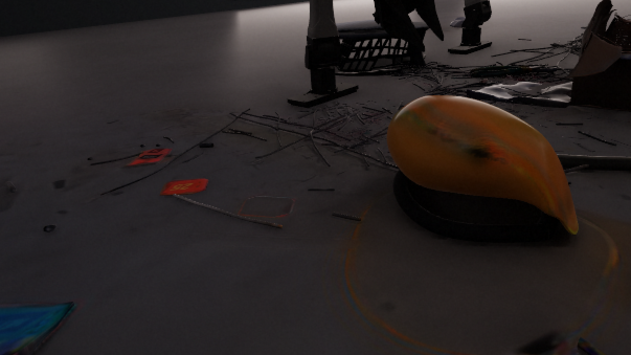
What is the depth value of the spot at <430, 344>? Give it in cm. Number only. 37.2
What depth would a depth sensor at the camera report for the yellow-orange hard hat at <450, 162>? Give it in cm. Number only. 46.7
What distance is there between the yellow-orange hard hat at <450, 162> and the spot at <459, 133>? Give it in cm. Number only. 3.4
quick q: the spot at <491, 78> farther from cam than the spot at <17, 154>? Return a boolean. True
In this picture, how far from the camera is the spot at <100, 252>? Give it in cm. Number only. 52.8
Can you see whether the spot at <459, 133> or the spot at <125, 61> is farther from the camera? spot at <125, 61>
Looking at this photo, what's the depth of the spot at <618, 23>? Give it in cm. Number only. 105.5
